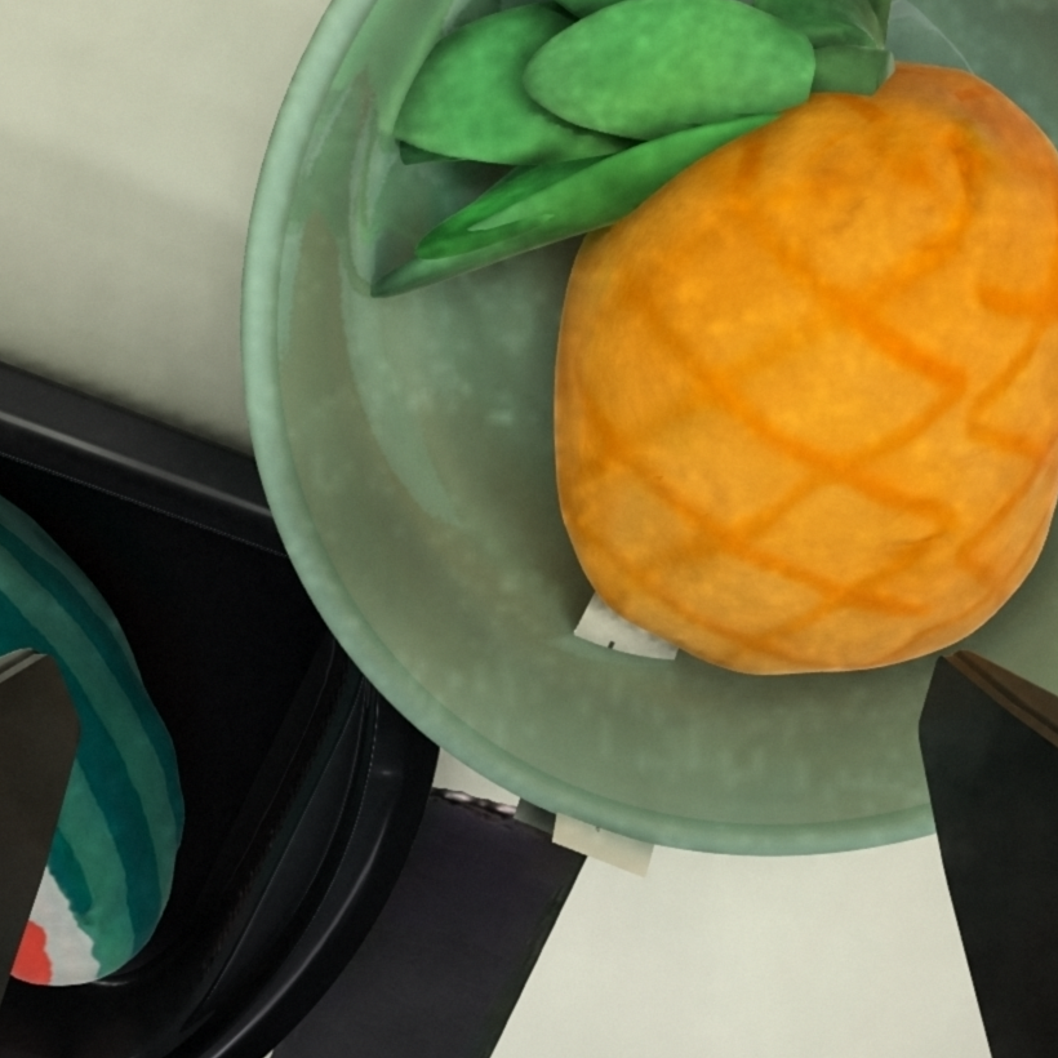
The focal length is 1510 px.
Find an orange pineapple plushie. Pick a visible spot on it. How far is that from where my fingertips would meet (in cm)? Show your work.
Where the fingertips would meet: at (498, 686), depth ≈ 12.9 cm
Orange pineapple plushie: at (752, 309), depth ≈ 20.3 cm
Ahead = object depth − fingertip depth = 20.3 − 12.9 = 7.4 cm
Right of the fingertips ≈ 3.1 cm
Down from the fingertips ≈ -3.8 cm
Distance = √(ahead² + right² + down²) = √(7.4² + 3.1² + (-3.8)²) = 8.9 cm
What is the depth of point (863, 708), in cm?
25.1
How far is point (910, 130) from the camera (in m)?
0.20
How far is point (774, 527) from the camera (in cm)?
21.2
